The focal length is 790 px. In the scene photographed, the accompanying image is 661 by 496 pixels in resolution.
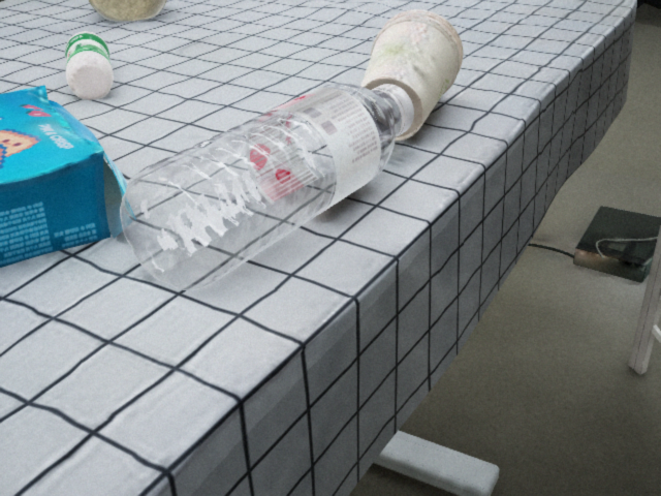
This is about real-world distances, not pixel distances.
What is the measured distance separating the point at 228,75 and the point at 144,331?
1.294ft

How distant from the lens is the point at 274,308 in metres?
0.389

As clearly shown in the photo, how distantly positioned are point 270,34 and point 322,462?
0.550 meters

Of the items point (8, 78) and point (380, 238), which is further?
point (8, 78)

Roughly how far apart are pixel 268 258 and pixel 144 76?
0.351m

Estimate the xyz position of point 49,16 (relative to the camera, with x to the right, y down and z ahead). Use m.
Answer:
(-0.330, -0.272, 0.924)

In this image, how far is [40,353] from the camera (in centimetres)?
35.7

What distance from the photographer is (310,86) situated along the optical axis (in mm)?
685

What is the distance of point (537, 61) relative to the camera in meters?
0.745

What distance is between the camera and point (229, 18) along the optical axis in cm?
90.4

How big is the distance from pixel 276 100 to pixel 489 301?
0.782 ft

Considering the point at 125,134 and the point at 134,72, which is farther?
the point at 134,72

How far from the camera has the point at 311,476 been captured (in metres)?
0.403

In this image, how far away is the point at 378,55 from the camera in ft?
1.889

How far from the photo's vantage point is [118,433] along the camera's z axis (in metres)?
0.311

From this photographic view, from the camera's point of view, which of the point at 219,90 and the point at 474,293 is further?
the point at 219,90

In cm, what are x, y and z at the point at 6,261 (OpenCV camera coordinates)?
(-17.3, 0.7, 42.1)

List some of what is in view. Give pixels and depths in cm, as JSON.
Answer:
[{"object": "clear plastic water bottle", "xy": [190, 230], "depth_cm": 37.1}]
